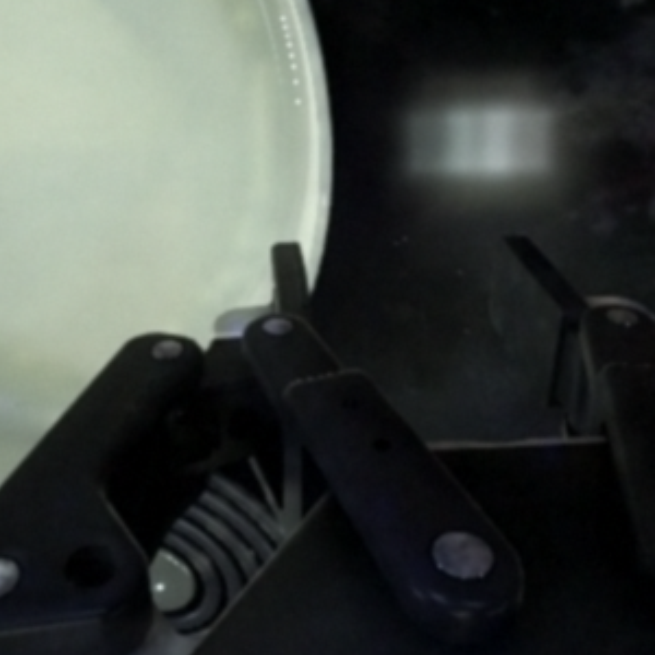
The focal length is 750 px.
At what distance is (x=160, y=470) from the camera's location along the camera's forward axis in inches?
4.92

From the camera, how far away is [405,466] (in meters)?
0.090

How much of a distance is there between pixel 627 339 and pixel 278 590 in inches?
2.88

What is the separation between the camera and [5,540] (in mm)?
83

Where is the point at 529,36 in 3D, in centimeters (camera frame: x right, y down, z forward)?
(6.3, -9.3, 23.7)

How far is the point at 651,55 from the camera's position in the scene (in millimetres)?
236

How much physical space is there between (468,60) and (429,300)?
0.297 ft

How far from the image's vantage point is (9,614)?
7.5cm

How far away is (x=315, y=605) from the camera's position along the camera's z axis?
8.1 centimetres

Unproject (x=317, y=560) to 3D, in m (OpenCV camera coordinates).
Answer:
(-0.001, 0.025, 0.086)

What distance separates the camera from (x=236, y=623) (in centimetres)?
7.9

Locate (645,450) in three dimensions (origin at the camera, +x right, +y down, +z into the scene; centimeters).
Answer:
(3.7, 1.4, 9.5)

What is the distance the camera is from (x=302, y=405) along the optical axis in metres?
0.102

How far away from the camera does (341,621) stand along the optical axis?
3.11 inches

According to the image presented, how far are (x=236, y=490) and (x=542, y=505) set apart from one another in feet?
0.848
